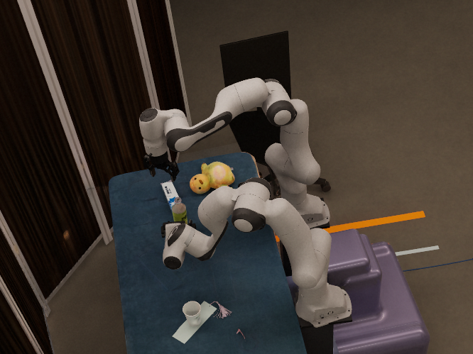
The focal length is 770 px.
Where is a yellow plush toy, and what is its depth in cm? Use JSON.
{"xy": [204, 180], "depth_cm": 355.1}
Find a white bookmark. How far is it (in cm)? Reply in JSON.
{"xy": [181, 332], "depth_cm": 314.4}
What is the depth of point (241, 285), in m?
3.250
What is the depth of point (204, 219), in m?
2.811
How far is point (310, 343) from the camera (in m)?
3.208
